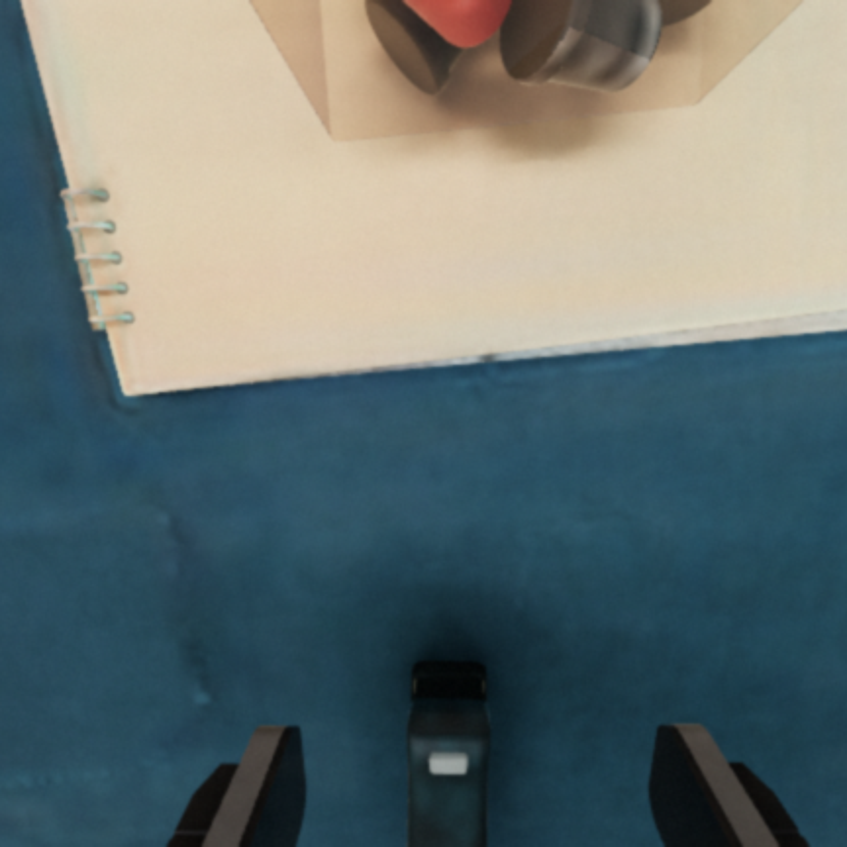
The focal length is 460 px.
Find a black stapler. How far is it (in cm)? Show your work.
Position in the image: (457, 814)
Edges: (408, 753), (490, 753)
Size in the image = 490 − 408 = 82 px
Real size ≈ 2.6 cm
Distance from the camera = focal length × real size / size in the image = 460 × 2.6 / 82 = 14.6 cm
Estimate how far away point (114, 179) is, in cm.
14.6
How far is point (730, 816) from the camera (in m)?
0.067
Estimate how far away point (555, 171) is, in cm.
14.4
